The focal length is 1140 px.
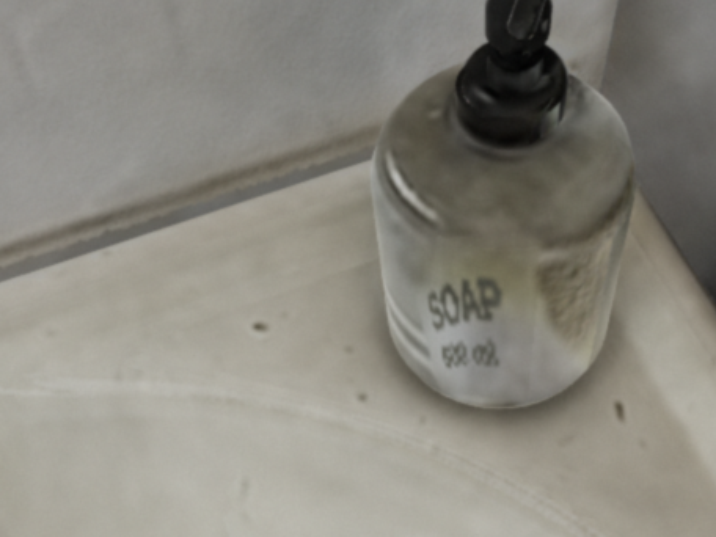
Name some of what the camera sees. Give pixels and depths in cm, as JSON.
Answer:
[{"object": "soap bottle", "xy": [500, 264], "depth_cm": 30.3}]

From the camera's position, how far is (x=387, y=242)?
329 millimetres

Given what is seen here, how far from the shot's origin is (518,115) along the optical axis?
0.289 metres

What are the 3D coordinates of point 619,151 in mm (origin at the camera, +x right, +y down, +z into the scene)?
(71, -32, 305)

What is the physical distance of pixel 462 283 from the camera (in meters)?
0.313

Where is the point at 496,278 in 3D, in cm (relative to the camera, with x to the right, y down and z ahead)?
(3.8, 0.3, 30.7)

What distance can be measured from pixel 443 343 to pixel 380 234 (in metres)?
0.041

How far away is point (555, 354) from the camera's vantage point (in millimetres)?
348

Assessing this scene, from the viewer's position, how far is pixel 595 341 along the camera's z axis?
14.33 inches

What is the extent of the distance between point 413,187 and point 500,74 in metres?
0.039

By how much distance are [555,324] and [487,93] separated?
77 millimetres

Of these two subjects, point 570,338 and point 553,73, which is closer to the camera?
point 553,73

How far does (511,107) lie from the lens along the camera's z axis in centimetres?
28.9

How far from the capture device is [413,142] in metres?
0.308

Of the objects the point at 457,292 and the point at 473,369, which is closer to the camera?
the point at 457,292

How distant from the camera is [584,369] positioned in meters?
0.374

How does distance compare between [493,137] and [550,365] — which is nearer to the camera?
[493,137]

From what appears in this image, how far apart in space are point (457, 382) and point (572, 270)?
7.2 centimetres
